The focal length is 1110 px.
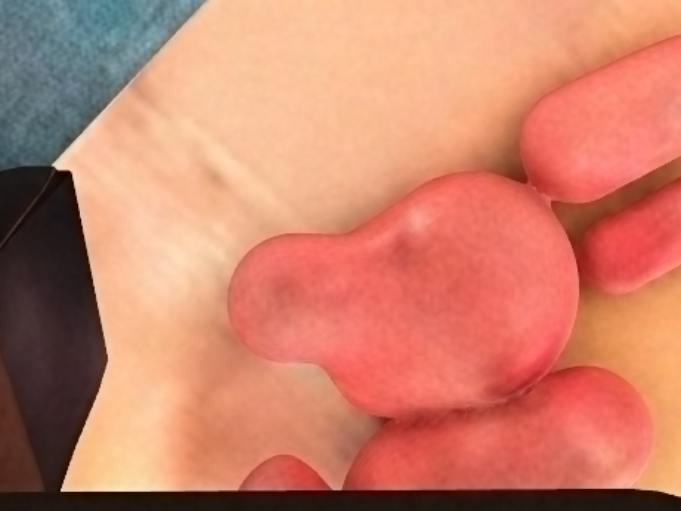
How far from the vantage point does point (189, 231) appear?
0.16 m

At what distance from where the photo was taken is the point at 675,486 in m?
0.16

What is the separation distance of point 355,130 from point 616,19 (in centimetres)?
3.9

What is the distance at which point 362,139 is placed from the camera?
15.2 cm

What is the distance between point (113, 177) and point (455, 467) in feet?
0.20

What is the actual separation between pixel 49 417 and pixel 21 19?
12.0 cm

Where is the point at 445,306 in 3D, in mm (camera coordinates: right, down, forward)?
(12, 6, 125)

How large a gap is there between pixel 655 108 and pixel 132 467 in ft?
0.29

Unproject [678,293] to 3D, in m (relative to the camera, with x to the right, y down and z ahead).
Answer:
(0.048, 0.005, 0.152)

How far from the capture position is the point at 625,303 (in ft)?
0.50

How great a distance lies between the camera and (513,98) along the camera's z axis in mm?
148

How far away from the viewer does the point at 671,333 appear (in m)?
0.15

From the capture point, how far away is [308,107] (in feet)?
0.50

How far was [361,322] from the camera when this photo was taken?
0.13 meters
